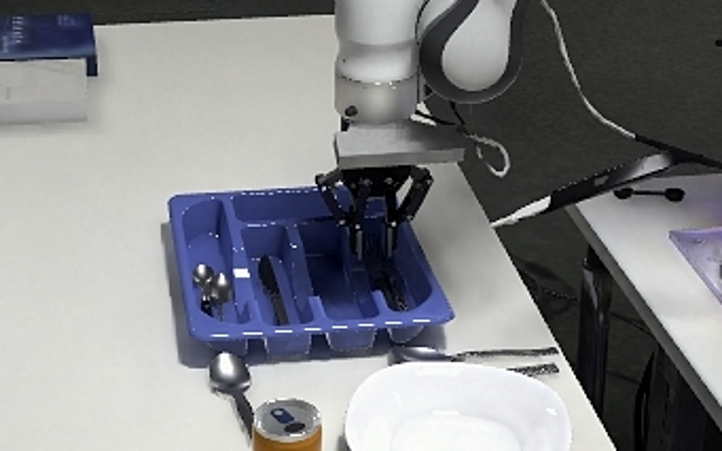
Input: Is the spoon @ column 403, row 352 or is the white book @ column 15, row 94 the farther one from the camera?
Output: white book
Input: Is point column 195, row 373 or is point column 276, row 109 the farther one from the camera?
Output: point column 276, row 109
Input: Is point column 89, row 397 or is point column 47, row 26 the farther one from the camera?
Output: point column 47, row 26
Input: Is point column 58, row 56 or is point column 96, row 227 the farther one from the camera?
Output: point column 58, row 56
Input: how about point column 388, row 138, is it farther than 3 feet from the camera
Output: yes
Input: What is the direct line distance between point column 47, row 26 and the spoon @ column 403, row 352 (feet)? Leave out the unit.
Output: 3.6
